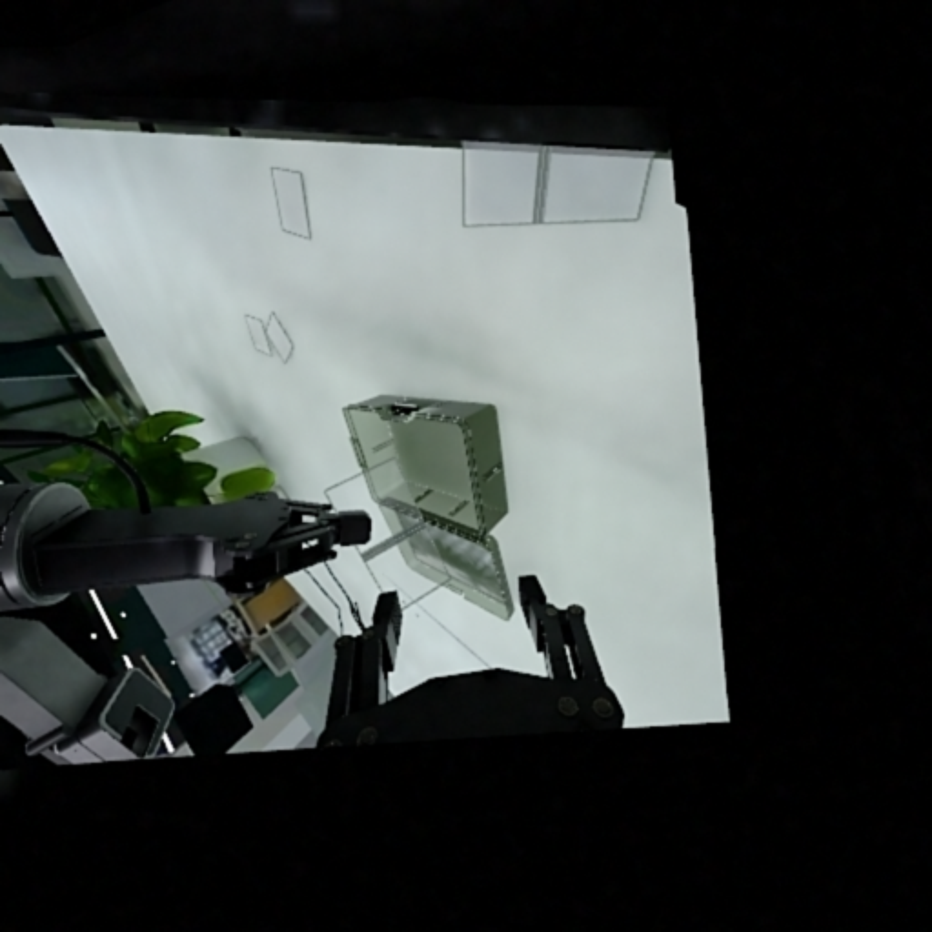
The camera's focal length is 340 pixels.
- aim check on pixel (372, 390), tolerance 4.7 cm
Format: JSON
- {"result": false}
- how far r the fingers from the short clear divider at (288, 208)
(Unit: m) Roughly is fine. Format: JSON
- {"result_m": 0.38}
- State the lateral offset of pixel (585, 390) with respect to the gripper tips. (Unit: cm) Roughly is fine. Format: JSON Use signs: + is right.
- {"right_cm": 9}
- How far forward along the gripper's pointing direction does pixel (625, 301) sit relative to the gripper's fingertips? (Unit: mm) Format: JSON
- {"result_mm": 59}
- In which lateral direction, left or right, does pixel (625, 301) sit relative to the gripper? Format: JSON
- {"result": "right"}
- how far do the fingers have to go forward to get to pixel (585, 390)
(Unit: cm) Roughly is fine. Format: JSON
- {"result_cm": 8}
